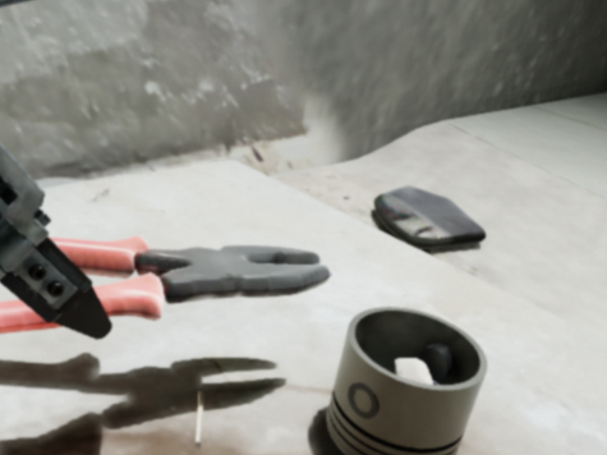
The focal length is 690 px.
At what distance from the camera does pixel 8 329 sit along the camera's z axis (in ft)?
0.76

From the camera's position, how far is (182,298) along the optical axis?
0.29 meters

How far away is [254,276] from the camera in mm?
304

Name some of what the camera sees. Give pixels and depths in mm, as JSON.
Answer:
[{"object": "piston", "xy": [363, 416], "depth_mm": 294}, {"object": "red handled pliers", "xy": [178, 285], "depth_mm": 284}]

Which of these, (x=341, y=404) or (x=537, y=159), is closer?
(x=341, y=404)

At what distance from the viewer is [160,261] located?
300 millimetres

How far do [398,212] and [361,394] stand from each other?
0.33 metres

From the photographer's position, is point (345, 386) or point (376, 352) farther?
point (376, 352)

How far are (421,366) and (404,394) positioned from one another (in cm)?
3.5

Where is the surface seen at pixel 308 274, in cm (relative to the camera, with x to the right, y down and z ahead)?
(0.2, 2.2, 32.0)

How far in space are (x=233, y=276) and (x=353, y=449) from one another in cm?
9.2

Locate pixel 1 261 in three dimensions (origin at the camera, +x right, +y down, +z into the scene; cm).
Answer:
(-8.6, 1.0, 19.1)

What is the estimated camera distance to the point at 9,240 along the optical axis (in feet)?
0.63

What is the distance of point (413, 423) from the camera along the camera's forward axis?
28.7cm

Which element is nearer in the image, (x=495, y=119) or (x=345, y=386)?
(x=345, y=386)

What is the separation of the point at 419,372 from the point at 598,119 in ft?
2.81

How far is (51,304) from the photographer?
0.733 feet

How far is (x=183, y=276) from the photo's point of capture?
0.947 ft
